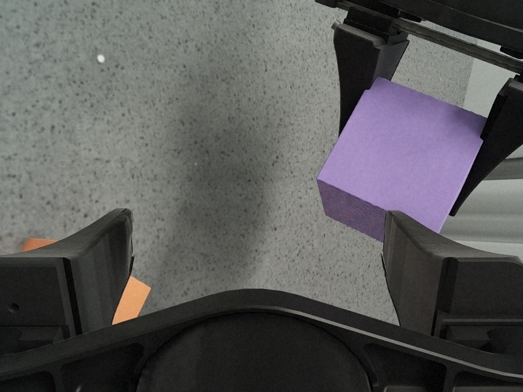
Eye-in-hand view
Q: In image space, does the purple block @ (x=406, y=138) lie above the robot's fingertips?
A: Yes.
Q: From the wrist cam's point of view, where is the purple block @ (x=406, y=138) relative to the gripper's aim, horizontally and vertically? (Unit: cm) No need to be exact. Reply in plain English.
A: Shift it 7 centimetres to the right and 2 centimetres up.
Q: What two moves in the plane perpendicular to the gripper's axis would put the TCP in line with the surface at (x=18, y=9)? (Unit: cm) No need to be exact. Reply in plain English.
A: The alignment correction needed for the surface at (x=18, y=9) in the gripper frame is 15 centimetres to the left and 7 centimetres up.
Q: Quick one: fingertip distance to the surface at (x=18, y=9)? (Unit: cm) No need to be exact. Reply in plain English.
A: Looks like 23 centimetres.
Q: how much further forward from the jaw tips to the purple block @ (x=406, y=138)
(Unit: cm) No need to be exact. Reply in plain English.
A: That'd be 5 centimetres.
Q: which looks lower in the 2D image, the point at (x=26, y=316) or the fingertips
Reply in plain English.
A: The point at (x=26, y=316) is lower in the 2D image.
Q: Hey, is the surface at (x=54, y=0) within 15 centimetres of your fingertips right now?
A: No.
